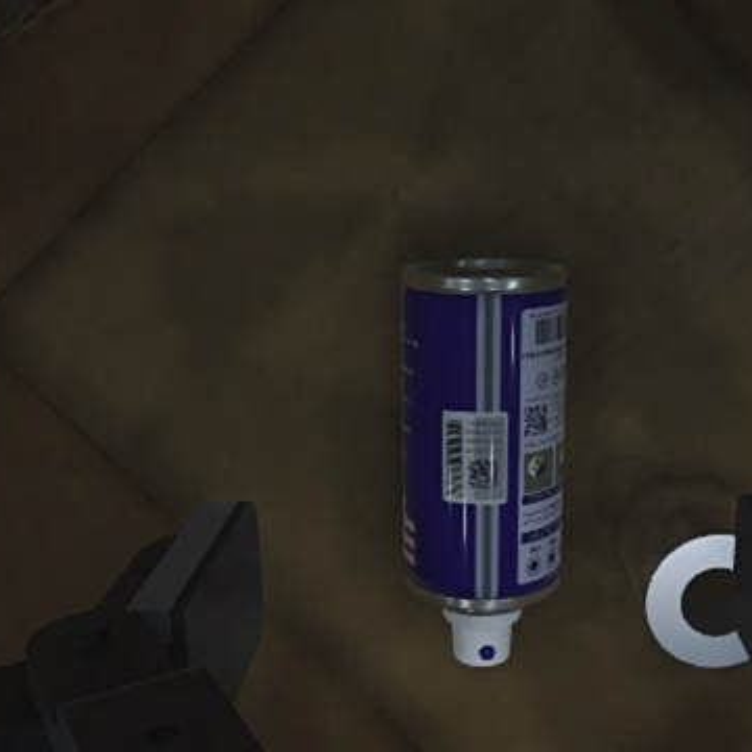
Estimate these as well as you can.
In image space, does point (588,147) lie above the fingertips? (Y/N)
Y
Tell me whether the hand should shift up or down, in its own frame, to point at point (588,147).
up
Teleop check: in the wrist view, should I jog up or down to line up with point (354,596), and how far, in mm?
83 millimeters down
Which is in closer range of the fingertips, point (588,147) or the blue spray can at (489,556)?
the blue spray can
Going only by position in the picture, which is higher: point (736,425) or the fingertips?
point (736,425)
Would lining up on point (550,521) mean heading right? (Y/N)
Y
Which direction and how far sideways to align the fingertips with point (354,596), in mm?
41 millimeters to the left
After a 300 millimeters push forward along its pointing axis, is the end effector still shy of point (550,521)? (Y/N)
N
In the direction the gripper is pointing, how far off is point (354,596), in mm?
~156 millimeters
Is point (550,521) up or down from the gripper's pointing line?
down
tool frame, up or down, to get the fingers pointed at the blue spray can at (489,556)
down
